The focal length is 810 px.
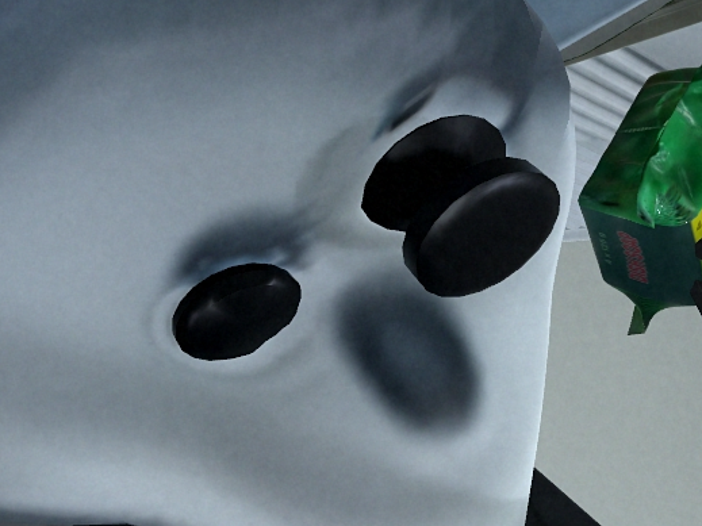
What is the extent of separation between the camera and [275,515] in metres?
0.068

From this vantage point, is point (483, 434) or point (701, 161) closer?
point (483, 434)

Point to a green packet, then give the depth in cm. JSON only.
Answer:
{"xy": [655, 214], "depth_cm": 38.9}

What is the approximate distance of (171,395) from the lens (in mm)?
63

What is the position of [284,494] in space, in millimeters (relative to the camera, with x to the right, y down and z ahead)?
(-5, 19, 66)

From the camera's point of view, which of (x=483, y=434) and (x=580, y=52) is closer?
(x=483, y=434)

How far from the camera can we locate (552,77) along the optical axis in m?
0.067

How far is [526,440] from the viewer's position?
0.076 meters

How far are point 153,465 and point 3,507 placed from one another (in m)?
0.012

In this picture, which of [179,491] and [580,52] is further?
[580,52]

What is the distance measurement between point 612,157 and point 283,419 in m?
0.394

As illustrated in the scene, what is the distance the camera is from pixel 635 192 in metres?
0.396

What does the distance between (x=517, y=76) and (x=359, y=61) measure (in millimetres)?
15

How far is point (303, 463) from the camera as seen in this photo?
0.213ft

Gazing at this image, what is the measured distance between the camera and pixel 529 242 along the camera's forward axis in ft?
0.203

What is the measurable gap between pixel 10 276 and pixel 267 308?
0.061 ft

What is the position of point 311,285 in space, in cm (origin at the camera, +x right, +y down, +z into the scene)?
(-0.3, 0.2, 6.3)

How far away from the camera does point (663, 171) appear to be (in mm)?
393
